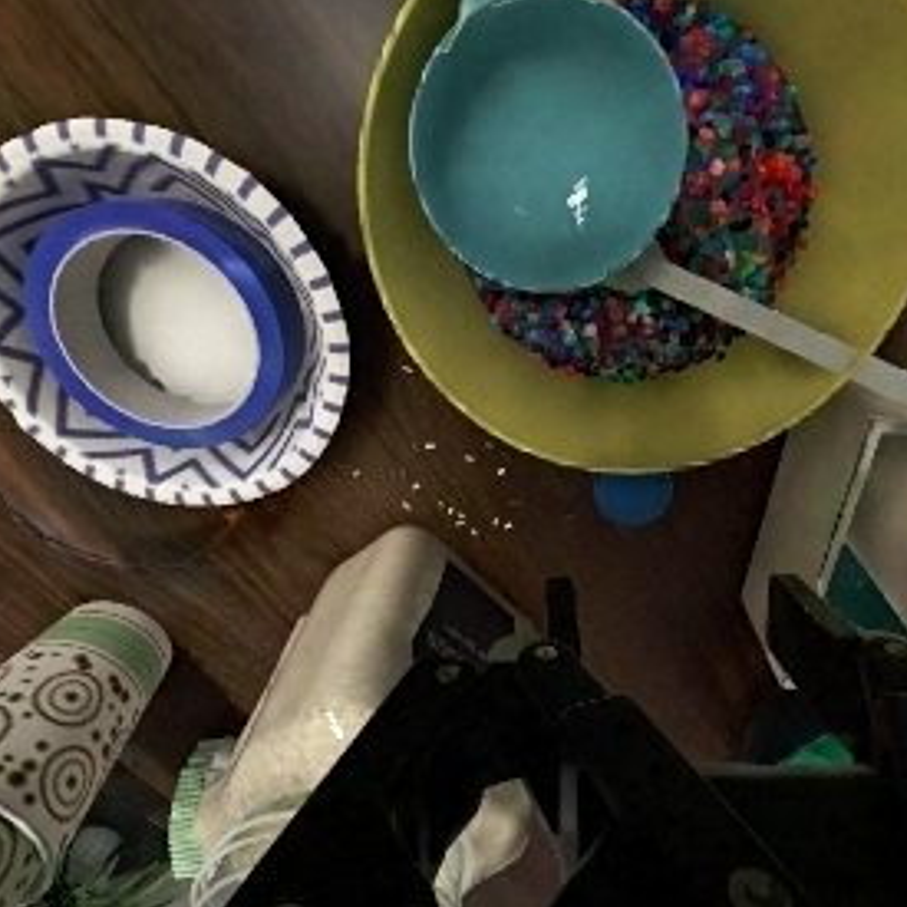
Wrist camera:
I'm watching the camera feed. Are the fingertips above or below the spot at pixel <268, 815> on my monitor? above
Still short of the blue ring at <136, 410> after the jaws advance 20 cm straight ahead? no
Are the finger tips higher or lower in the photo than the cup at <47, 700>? higher
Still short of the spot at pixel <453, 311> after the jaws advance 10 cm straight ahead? no
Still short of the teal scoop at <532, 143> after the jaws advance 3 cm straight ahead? yes
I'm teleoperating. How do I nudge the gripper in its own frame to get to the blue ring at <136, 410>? 20.3 cm left, 4.0 cm up and 9.4 cm forward
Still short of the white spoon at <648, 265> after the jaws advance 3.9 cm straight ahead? yes
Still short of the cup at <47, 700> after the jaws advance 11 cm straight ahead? no
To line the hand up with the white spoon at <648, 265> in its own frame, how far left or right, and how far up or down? 0.4 cm right and 9.6 cm up
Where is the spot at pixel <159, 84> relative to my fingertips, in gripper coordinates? 17.9 cm left, 16.4 cm up and 9.2 cm forward
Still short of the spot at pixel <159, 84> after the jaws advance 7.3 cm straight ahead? yes
